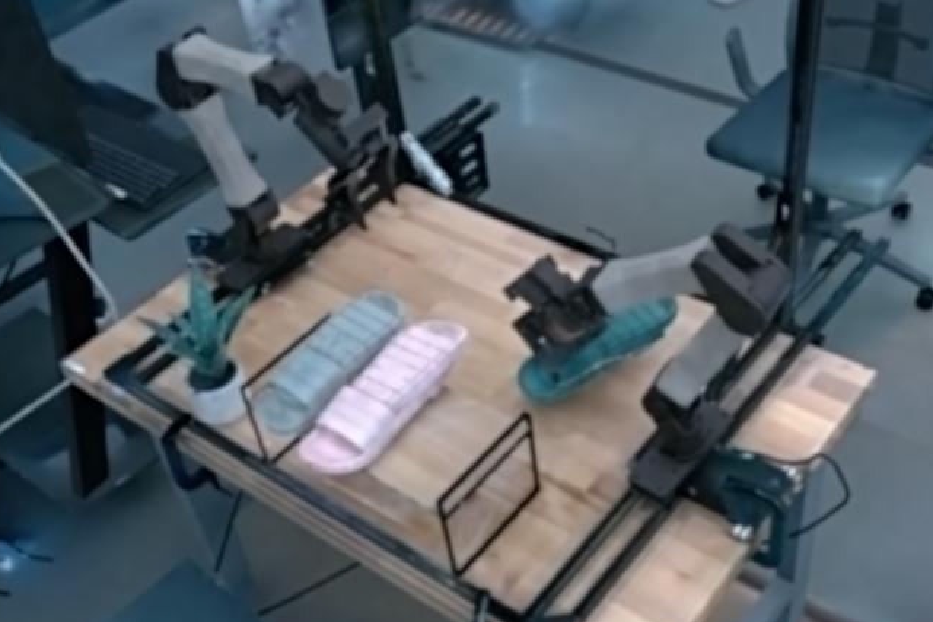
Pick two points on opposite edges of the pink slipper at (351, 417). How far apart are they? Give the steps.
Real size ≈ 10.3 cm
Opposite edges: (332, 400), (385, 447)
Size in pixels = √((385 − 332)² + (447 − 400)²) = 71 px
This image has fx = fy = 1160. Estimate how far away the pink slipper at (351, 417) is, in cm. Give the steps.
Depth = focal length × real size / size in pixels = 1160 × 10.3 / 71 = 168.3 cm
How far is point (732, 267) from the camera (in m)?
1.453
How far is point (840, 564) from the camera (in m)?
2.637
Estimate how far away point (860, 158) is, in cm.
292.5
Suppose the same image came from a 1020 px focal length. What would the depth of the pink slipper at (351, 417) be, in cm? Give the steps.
Depth = focal length × real size / size in pixels = 1020 × 10.3 / 71 = 148.0 cm
